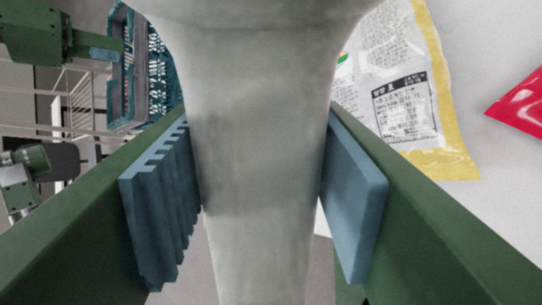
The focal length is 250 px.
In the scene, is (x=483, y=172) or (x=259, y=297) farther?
(x=483, y=172)

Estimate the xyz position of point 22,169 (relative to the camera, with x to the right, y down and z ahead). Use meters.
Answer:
(-0.541, 0.036, 0.555)

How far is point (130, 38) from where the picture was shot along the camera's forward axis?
523 millimetres

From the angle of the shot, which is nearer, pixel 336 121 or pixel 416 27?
pixel 336 121

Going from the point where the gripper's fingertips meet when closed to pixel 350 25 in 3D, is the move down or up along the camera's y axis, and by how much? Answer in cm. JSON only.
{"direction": "up", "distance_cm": 1.8}

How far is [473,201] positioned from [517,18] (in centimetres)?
17.8

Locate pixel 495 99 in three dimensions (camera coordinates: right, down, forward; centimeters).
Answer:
(21.9, -5.1, 24.8)

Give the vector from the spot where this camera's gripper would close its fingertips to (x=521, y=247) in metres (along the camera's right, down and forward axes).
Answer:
(0.238, 0.094, 0.156)

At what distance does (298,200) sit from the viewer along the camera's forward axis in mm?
60

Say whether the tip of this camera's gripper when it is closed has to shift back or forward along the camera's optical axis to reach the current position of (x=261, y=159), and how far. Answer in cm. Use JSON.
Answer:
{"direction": "back", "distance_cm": 2.9}

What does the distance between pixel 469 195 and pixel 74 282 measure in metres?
0.331

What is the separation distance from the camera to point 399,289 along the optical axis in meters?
0.035

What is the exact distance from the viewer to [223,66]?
0.046 meters

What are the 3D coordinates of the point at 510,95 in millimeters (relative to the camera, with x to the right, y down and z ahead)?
(210, -50, 223)

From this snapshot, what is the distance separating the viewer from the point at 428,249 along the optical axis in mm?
29

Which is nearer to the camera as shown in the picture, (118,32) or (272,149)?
(272,149)

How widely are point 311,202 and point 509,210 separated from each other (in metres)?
0.287

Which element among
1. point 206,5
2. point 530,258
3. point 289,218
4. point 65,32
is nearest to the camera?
point 206,5

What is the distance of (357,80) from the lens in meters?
0.284

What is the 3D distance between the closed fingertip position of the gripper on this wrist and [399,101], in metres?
0.217

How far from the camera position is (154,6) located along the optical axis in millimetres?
40

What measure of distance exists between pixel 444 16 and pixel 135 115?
0.522m

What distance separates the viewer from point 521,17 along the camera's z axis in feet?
0.768

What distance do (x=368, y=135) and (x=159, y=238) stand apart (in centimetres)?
4.4

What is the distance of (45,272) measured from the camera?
0.024 meters

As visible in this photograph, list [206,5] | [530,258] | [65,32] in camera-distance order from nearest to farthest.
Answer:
[206,5] → [530,258] → [65,32]

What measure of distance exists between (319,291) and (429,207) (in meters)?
1.516
